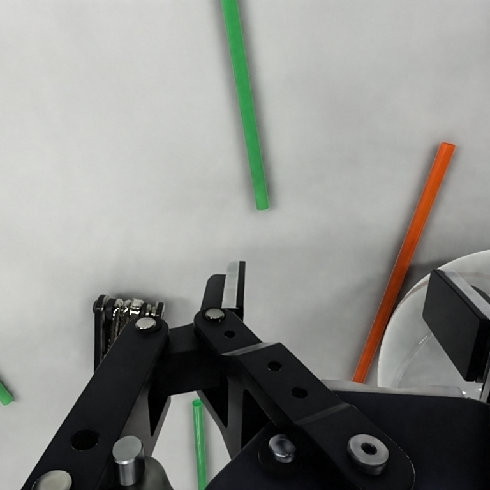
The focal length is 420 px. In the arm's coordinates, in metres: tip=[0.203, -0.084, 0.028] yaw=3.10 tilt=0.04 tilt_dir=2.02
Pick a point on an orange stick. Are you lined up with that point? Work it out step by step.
Orange stick: at (436, 177)
Going straight down, the gripper lands at: (300, 203)
Offset right in the picture ≈ 0.074 m
Offset up in the picture ≈ 0.021 m
Picture right, in the arm's axes = (cos(yaw), sin(yaw)) = (cos(3.10), sin(3.10)) = (-0.999, 0.042)
Picture up, in the arm's axes = (-sin(yaw), cos(yaw)) = (-0.042, -0.999)
Move = offset right · picture right + offset up · picture up = 0.074 · (-0.999, 0.042) + 0.021 · (-0.042, -0.999) = (-0.075, -0.018) m
New position = tip + move = (0.203, -0.084) + (-0.075, -0.018) = (0.128, -0.102) m
Distance to move = √((-0.075)² + (-0.018)²) = 0.077 m
Lined up (within 0.02 m)? 0.077 ≥ 0.02, so no
